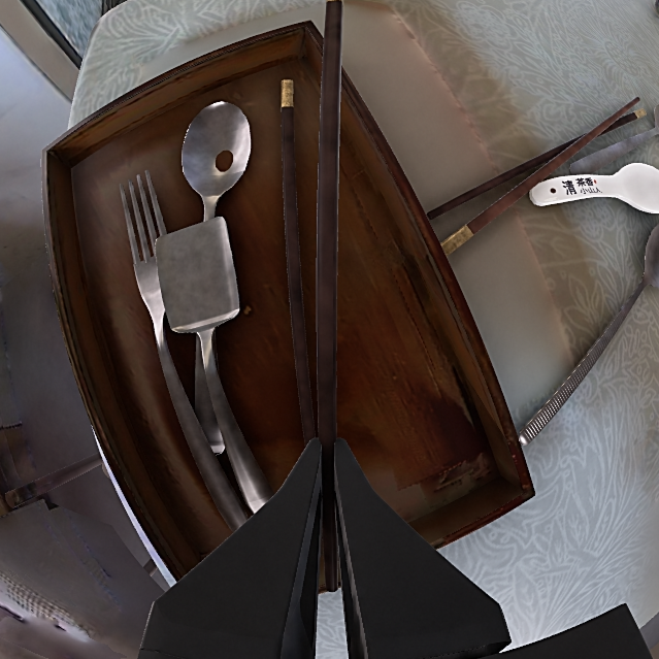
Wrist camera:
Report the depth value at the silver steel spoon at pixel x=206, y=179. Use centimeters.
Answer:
16.4 centimeters
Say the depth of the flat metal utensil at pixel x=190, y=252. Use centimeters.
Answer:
15.6 centimeters
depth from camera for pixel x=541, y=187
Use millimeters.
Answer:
164 millimeters
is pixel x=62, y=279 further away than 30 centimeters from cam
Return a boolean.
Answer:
false
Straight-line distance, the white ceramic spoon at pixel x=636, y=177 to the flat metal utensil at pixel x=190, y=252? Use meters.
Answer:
0.297 meters
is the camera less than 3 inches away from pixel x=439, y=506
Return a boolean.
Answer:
false
